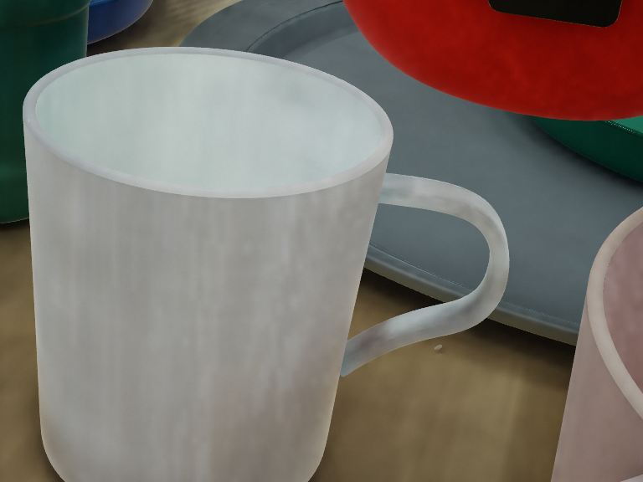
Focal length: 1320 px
How far is the white cup located at 210,296 from me, looking through this camera? Use m.
about 0.242 m
Say the depth of the spot at pixel 437,12. Use m.
about 0.236 m
How far would I have to move to get from the white cup located at 210,296 to the spot at pixel 90,218 in a straight line? Use m.
about 0.026 m
Compute the depth of the spot at pixel 633,140 in camera coordinates. Use m.
about 0.436 m
